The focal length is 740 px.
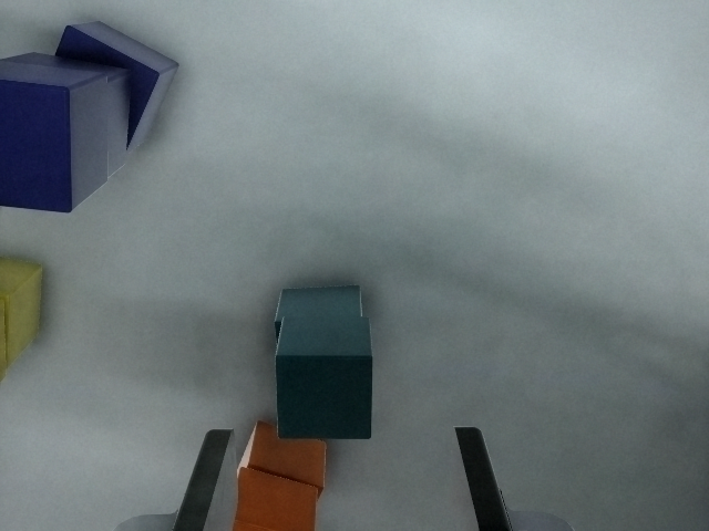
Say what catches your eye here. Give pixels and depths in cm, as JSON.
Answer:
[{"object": "yellow block", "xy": [23, 283], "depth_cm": 22.3}, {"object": "dark blue block", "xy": [156, 77], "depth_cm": 19.2}, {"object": "dark teal cube", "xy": [338, 379], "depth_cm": 19.4}]

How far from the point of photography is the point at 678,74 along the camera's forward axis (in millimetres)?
218

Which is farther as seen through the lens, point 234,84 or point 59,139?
point 234,84

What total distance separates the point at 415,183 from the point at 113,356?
11.6 cm

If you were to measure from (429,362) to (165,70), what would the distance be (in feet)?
0.411

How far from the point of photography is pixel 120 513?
272 mm

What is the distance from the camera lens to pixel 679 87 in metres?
0.220

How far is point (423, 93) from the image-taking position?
219 millimetres

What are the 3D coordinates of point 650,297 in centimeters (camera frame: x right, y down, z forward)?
(9.7, 1.0, 24.3)

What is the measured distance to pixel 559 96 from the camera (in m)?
0.220

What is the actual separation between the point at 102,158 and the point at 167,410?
4.57 inches

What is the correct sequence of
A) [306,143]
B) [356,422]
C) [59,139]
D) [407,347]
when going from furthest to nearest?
[407,347] → [306,143] → [356,422] → [59,139]

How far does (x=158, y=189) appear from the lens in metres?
0.229

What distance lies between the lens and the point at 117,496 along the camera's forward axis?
0.269 meters

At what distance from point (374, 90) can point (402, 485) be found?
14.1 cm

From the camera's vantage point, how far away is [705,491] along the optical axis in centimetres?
27.1

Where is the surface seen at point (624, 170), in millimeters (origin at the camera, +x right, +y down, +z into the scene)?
(83, -29, 228)

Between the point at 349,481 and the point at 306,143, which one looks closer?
the point at 306,143
